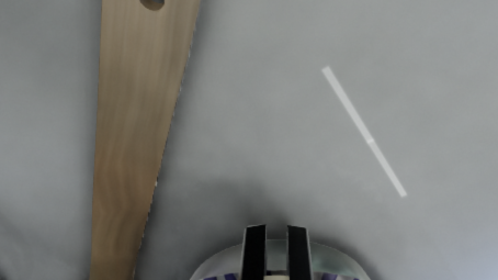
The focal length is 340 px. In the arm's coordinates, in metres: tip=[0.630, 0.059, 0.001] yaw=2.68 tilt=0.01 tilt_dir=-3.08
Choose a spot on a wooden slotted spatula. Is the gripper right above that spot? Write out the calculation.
Wooden slotted spatula: at (142, 100)
Spot straight below the gripper: (274, 175)
Gap right in the image ≈ -0.045 m
Gap up in the image ≈ 0.043 m
Image right, in the arm's axes = (cos(yaw), sin(yaw)) = (cos(2.68), sin(2.68)) = (-0.895, 0.445)
Image up, in the arm's axes = (-sin(yaw), cos(yaw)) = (-0.445, -0.895)
Move = gap right × image right + gap up × image up = -0.045 × (-0.895, 0.445) + 0.043 × (-0.445, -0.895) = (0.021, -0.059) m
Goal = tip + move = (0.630, 0.059) + (0.021, -0.059) = (0.651, 0.000) m
Distance to move = √(0.021² + (-0.059)²) = 0.063 m
Lined up (within 0.02 m)? 0.063 ≥ 0.02, so no
